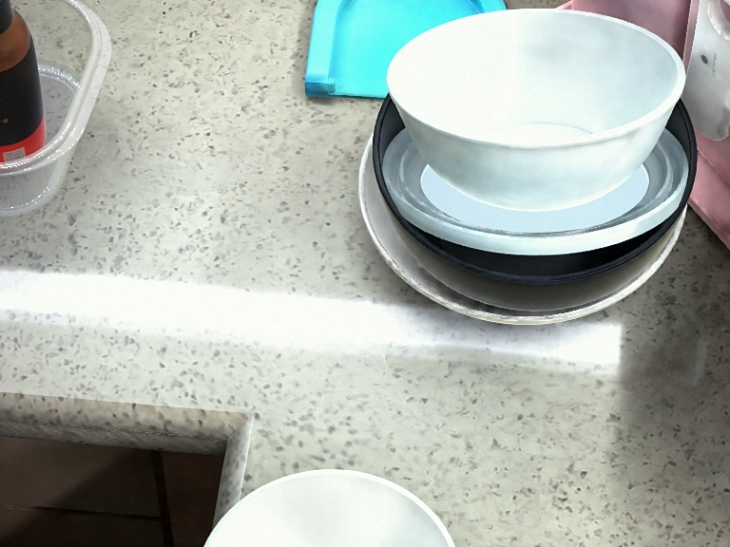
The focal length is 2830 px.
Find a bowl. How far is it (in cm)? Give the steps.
Pixel: (505, 84)
Opposite edges: (398, 110), (672, 110)
Size in the image = 672 - 398 = 274 px
Physical size: about 13.7 cm
Distance from the camera = focal length * physical size / size in the image = 2830 * 13.7 / 274 = 141.5 cm
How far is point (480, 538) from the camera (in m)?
1.43
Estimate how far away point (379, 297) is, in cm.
151.3
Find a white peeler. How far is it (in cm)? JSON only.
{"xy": [722, 71], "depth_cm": 145.4}
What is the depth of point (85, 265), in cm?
152.0
